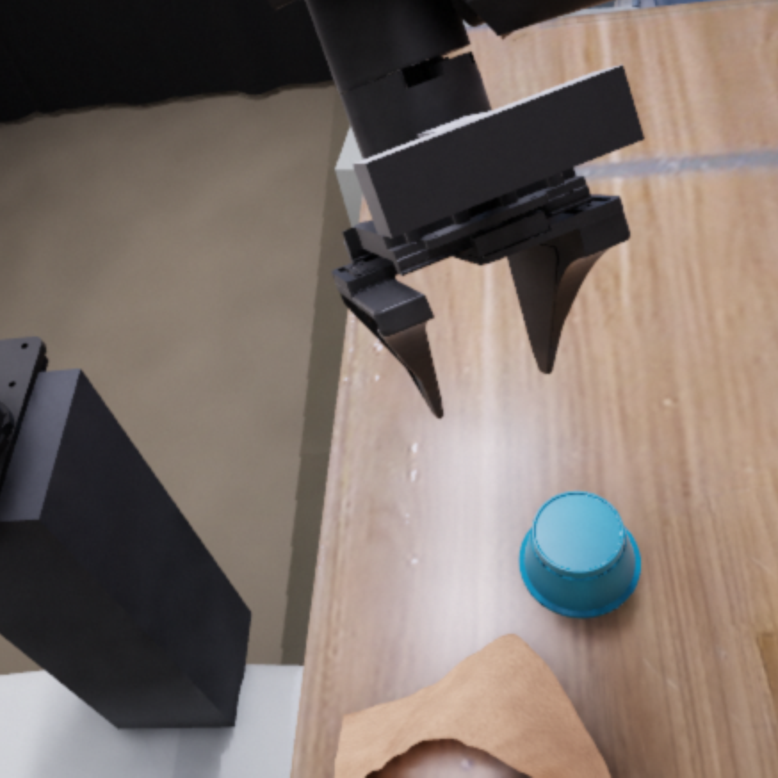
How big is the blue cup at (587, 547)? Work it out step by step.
True span ≈ 7.6 cm
Edges: (555, 612), (610, 502)
Span in the image = √((610 - 555)² + (612 - 502)²) = 123 px
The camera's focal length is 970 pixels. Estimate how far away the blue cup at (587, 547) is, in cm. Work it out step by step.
Distance from the camera = focal length × true span / span in the image = 970 × 7.6 / 123 = 59.9 cm
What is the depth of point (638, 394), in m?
0.686
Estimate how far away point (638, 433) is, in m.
0.667
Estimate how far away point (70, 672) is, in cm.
97.7
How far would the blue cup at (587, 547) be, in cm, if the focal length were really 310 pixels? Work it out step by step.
Distance from the camera = focal length × true span / span in the image = 310 × 7.6 / 123 = 19.2 cm
